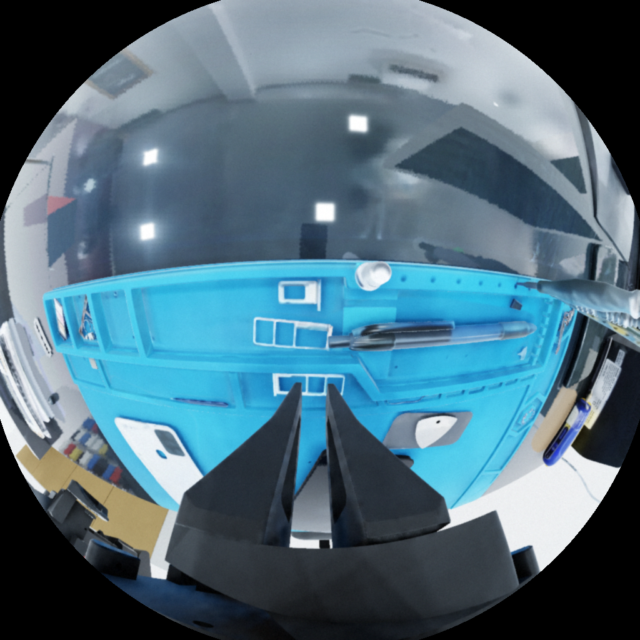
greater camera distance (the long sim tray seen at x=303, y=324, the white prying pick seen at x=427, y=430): the white prying pick
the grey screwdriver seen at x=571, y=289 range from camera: 2 inches
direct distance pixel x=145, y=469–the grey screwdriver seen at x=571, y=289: 14 inches
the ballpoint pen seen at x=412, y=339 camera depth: 4 inches
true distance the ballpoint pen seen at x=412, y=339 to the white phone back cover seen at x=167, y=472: 9 inches
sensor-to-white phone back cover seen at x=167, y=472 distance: 6 inches
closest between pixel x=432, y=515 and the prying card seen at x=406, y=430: pixel x=432, y=515
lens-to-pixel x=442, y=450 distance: 6 inches
